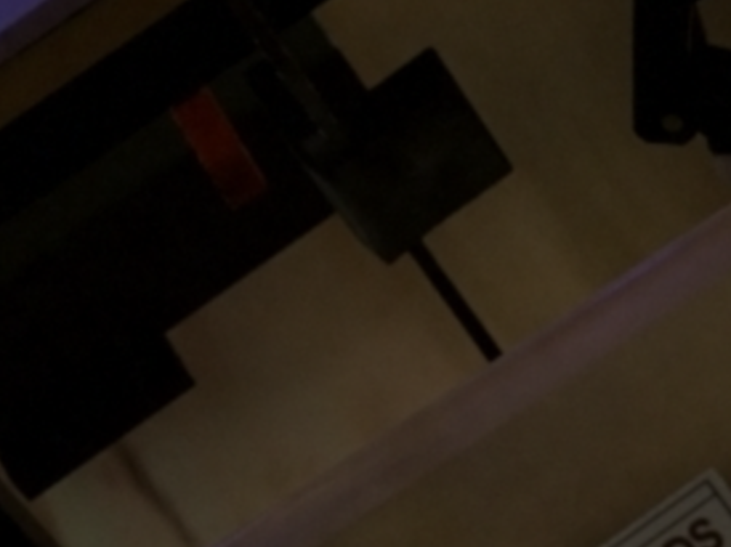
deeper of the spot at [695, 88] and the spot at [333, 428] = the spot at [333, 428]
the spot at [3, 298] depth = 2.12 m
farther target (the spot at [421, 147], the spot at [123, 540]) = the spot at [123, 540]
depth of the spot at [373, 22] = 2.38 m
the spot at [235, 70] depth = 2.13 m
